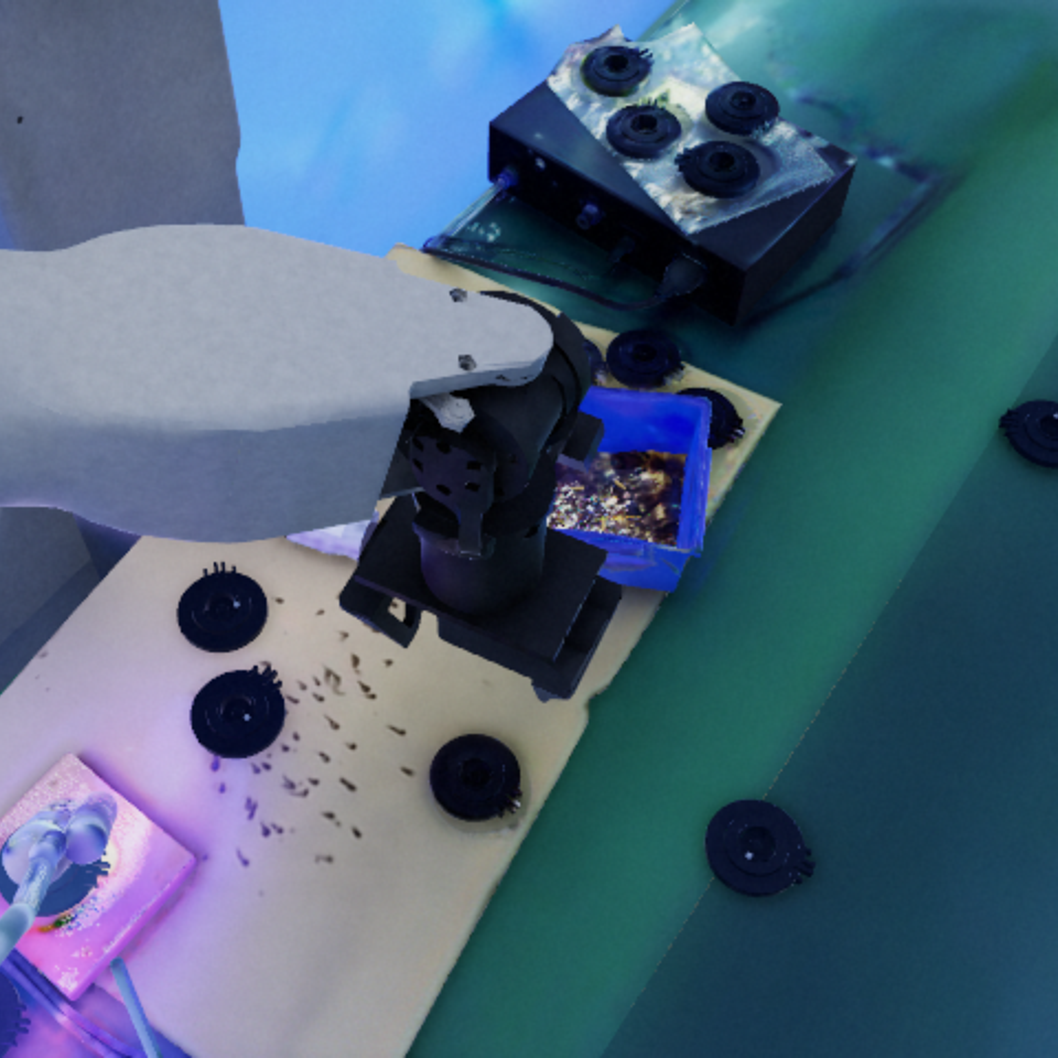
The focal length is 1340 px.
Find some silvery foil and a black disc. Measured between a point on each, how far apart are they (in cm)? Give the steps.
Silvery foil: pixel (682, 76), depth ≈ 101.3 cm
Black disc: pixel (743, 862), depth ≈ 72.5 cm
Offset in the image plane ≈ 52.1 cm
Depth offset = 101.3 − 72.5 = 28.8 cm
Total distance = √(offset in the image plane² + depth offset²) = √(52.1² + 28.8²) = 59.5 cm
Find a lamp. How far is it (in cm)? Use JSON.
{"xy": [76, 825], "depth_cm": 59.1}
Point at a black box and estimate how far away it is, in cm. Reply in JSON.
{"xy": [519, 155], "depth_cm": 98.4}
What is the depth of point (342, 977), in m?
0.696
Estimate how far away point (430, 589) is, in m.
0.625
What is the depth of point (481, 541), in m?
0.553
